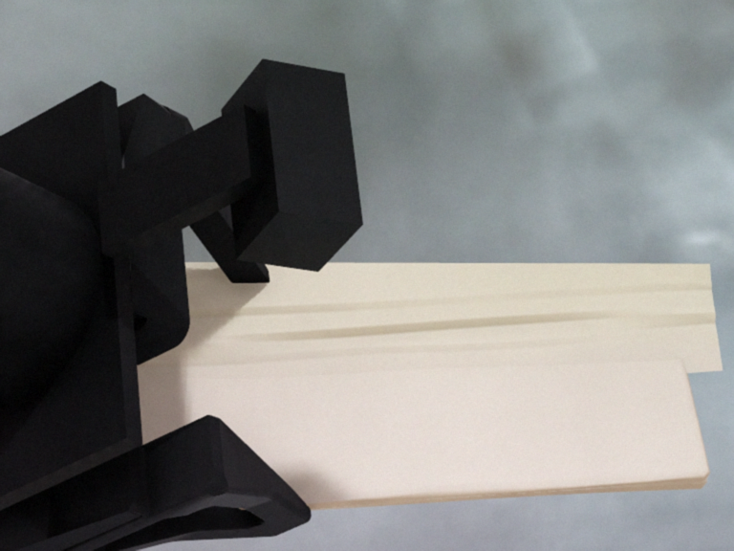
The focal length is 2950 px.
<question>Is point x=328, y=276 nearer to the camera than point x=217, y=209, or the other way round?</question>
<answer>point x=217, y=209</answer>
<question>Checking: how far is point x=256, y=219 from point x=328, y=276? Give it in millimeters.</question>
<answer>Around 139 mm, point to point.</answer>
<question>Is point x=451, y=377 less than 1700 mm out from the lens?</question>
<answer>Yep.</answer>
